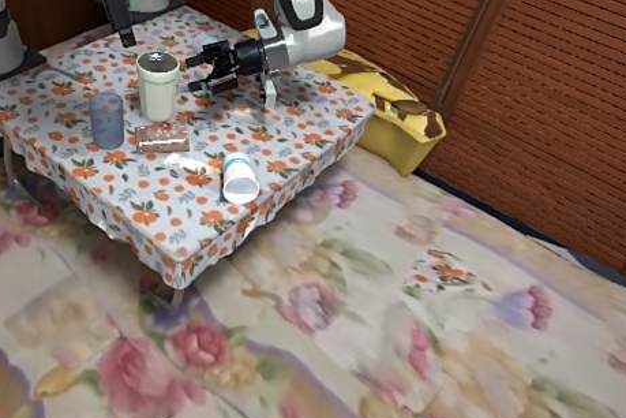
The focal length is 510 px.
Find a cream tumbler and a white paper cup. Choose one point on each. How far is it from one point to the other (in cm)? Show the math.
Cream tumbler: pixel (154, 77), depth ≈ 103.4 cm
White paper cup: pixel (235, 193), depth ≈ 99.9 cm
Difference in the image plane ≈ 28.6 cm
Depth difference = 103.4 − 99.9 = 3.5 cm
Total distance = √(difference in the image plane² + depth difference²) = √(28.6² + 3.5²) = 28.8 cm
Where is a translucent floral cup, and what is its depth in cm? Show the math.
Position in the image: (164, 137)
Edges: (135, 139), (189, 135)
Size in pixels = √((189 − 135)² + (139 − 135)²) = 54 px
Real size ≈ 10.7 cm
Distance from the camera = focal length × real size / size in pixels = 510 × 10.7 / 54 = 101.1 cm
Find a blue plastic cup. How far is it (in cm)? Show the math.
Position in the image: (113, 116)
Edges: (104, 91), (110, 150)
Size in pixels = √((110 − 104)² + (150 − 91)²) = 59 px
Real size ≈ 11.8 cm
Distance from the camera = focal length × real size / size in pixels = 510 × 11.8 / 59 = 102.0 cm
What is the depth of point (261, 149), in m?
1.108
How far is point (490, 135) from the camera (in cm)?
156.6
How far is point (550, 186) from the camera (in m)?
1.517
